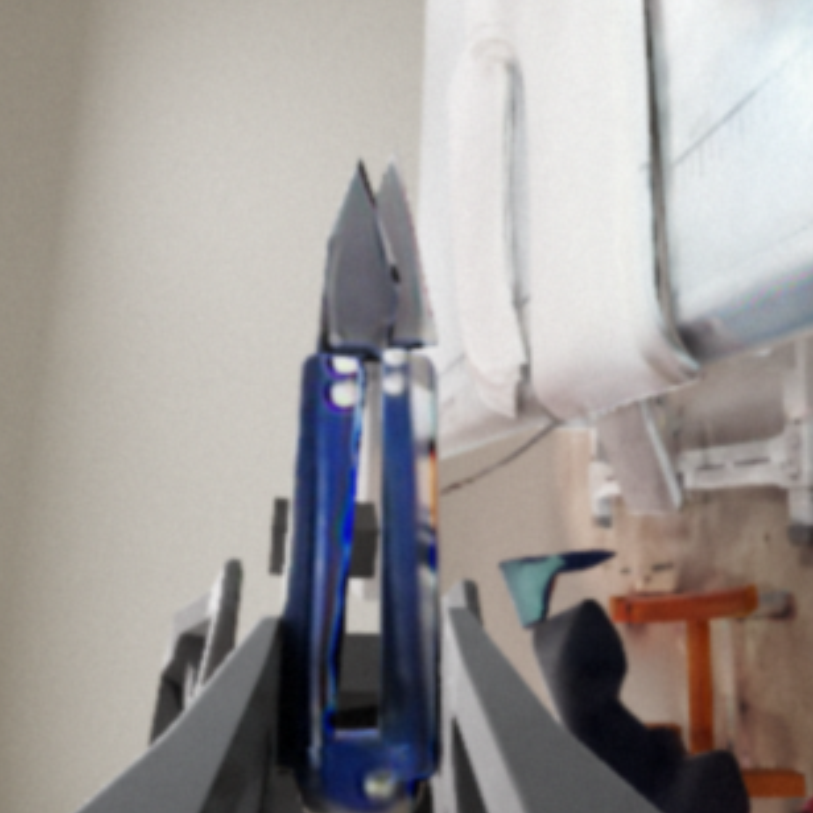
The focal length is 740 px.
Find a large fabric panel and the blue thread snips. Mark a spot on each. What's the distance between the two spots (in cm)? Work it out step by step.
Large fabric panel: pixel (608, 260), depth ≈ 25.7 cm
Blue thread snips: pixel (362, 785), depth ≈ 10.4 cm
Offset in the image plane ≈ 12.9 cm
Depth offset = 25.7 − 10.4 = 15.3 cm
Distance = √(offset in the image plane² + depth offset²) = √(12.9² + 15.3²) = 20.0 cm
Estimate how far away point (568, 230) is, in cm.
29.7
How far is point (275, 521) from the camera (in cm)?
29.0
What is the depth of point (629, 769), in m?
1.19
